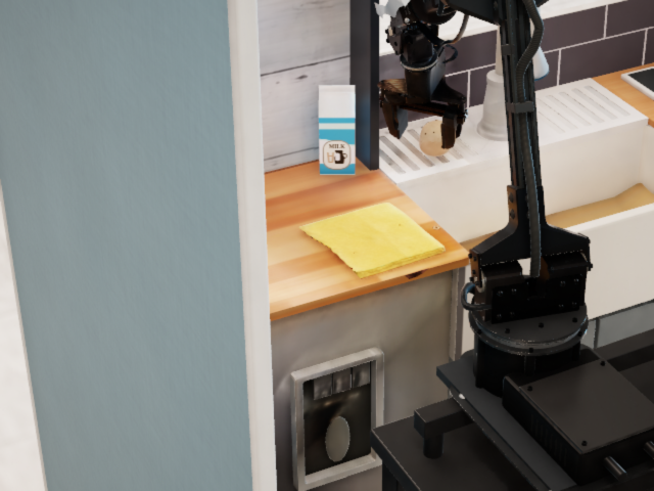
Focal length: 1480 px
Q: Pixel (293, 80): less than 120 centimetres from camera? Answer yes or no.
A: no
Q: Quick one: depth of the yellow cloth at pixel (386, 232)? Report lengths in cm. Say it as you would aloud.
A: one hundred fifty-six centimetres
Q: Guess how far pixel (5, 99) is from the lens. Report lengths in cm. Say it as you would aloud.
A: one hundred forty-eight centimetres
